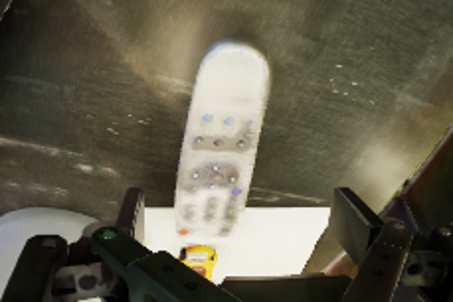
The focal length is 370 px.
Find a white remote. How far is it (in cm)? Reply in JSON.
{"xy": [218, 172], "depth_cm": 22.3}
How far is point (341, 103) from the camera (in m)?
0.22
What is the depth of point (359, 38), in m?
0.19
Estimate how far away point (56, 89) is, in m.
0.21
